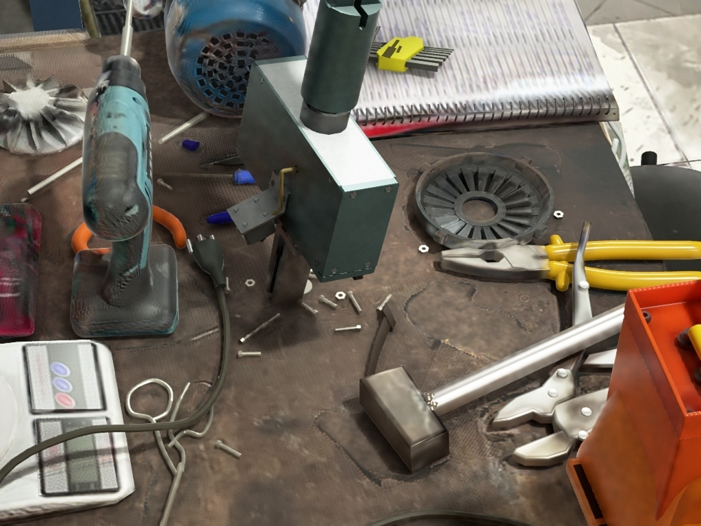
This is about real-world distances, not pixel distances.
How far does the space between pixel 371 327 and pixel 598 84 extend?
13.23 inches

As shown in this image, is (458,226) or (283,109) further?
(458,226)

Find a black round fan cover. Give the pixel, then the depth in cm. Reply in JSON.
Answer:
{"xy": [519, 188], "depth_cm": 123.2}

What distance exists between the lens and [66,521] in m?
1.000

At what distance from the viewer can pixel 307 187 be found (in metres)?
1.029

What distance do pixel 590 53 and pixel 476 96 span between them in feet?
0.414

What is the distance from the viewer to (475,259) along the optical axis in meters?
1.160

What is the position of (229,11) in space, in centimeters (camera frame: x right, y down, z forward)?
(-9.7, -20.2, 120.6)

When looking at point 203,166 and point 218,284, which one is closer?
point 218,284

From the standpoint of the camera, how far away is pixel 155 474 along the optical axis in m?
1.028

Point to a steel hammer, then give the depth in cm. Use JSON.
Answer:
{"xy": [426, 440], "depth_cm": 101.6}

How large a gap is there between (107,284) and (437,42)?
1.335 feet

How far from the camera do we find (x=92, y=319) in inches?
43.17

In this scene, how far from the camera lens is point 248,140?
110.4 centimetres

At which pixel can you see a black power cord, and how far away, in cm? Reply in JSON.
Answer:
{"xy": [209, 264], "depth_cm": 115.0}

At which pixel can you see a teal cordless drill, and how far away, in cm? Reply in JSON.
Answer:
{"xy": [142, 305], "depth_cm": 110.3}

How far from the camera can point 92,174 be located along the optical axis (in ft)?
3.252

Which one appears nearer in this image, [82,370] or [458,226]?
[82,370]

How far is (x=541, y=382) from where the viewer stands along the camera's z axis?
1092 millimetres

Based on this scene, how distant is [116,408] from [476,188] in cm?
36.2

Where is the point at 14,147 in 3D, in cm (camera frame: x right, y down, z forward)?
(-28.3, -9.7, 125.6)

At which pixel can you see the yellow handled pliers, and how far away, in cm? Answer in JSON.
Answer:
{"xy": [521, 260], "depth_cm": 115.9}
